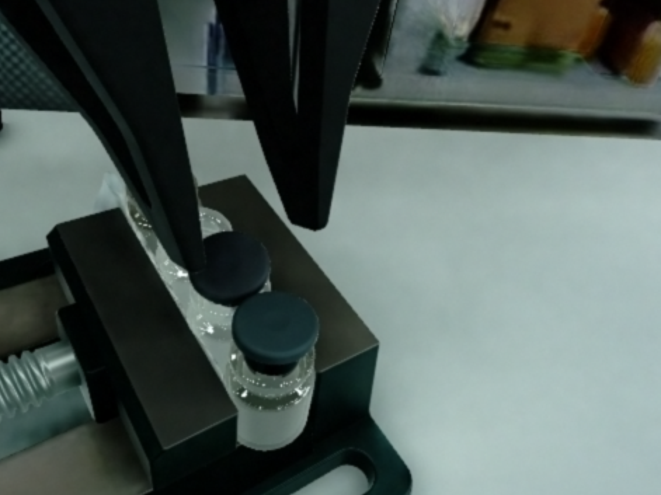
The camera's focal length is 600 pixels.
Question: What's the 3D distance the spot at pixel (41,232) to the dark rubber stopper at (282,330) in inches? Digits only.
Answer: 5.5

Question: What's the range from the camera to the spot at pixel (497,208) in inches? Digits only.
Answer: 10.8

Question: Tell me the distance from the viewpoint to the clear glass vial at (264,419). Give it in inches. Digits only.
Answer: 5.5

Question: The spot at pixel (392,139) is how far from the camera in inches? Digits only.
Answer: 11.9

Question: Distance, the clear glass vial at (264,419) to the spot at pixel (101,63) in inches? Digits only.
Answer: 3.3

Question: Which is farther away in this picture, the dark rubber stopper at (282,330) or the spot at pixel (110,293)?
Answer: spot at pixel (110,293)

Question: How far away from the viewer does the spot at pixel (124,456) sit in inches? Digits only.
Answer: 5.8

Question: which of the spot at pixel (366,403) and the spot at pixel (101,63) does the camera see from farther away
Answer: spot at pixel (366,403)

